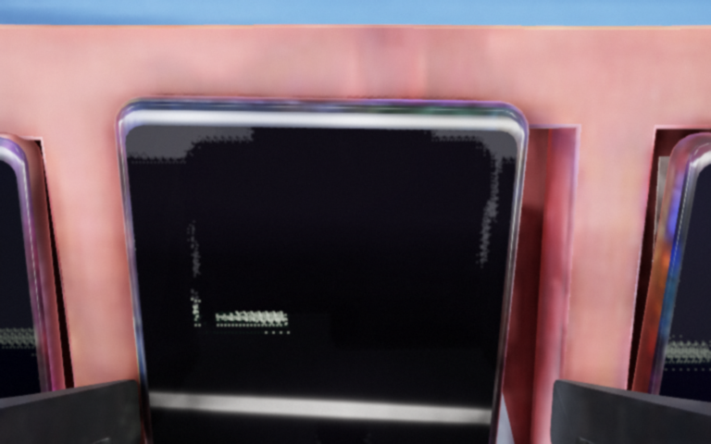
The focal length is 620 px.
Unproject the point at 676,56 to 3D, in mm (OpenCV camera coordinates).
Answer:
(63, -32, 122)

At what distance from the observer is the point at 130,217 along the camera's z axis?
11.8 cm

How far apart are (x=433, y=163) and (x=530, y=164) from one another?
1.45 inches

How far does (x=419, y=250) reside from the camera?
12.1 centimetres

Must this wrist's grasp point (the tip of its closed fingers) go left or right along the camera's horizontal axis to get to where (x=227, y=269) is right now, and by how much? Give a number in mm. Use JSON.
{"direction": "left", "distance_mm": 23}

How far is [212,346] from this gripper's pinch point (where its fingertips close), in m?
0.03

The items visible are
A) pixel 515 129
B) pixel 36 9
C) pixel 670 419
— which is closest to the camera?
pixel 670 419

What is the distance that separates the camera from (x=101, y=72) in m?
0.12

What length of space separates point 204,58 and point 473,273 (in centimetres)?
6.7

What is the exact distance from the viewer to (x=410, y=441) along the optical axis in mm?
135

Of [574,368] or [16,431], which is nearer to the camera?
[16,431]

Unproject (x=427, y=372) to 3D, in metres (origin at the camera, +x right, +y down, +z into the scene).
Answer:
(0.015, 0.031, 0.130)

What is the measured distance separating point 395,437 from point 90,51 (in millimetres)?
100

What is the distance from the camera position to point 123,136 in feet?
0.37

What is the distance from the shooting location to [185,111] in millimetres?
113

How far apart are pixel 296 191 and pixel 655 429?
0.07 metres

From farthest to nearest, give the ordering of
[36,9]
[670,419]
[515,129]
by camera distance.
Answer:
1. [36,9]
2. [515,129]
3. [670,419]

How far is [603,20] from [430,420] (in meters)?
0.89

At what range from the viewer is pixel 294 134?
11.4 centimetres

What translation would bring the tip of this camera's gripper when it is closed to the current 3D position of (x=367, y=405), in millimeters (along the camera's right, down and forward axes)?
(5, -1, -2)

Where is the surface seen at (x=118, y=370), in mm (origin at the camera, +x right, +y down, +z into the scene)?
(-50, 32, 132)

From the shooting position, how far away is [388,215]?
0.391ft

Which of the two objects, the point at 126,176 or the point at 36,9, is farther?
the point at 36,9

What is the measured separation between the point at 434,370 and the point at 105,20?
892mm

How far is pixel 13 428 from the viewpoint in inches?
3.44

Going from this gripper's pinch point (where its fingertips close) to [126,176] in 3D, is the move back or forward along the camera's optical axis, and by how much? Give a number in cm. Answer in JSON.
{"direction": "back", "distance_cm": 1.8}
